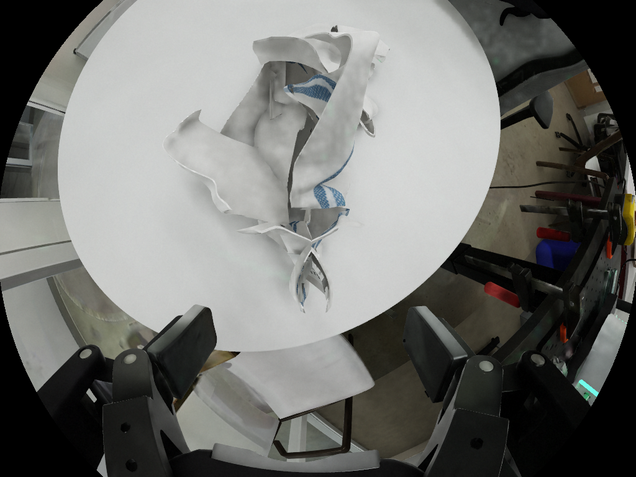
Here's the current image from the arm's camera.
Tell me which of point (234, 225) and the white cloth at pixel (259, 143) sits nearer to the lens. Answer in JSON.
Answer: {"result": "white cloth at pixel (259, 143)"}
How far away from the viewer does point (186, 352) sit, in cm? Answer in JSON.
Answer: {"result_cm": 6.1}
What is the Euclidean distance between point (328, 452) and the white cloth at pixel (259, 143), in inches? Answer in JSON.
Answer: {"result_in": 30.3}
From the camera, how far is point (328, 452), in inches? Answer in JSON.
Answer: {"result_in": 17.1}
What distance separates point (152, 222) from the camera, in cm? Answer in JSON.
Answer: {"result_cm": 23.8}
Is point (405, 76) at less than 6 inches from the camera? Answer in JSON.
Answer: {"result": false}
